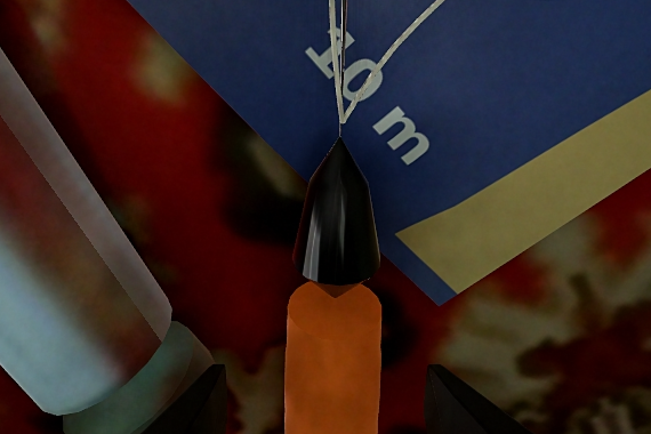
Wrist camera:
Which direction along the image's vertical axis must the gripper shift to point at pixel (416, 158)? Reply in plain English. Go up.
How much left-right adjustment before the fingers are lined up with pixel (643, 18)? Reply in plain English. 2.4 in to the right or so.
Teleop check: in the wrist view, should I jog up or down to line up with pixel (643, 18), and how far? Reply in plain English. Pixel (643, 18) is 3.2 in up.
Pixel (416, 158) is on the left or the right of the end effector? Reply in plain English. Right, I think.
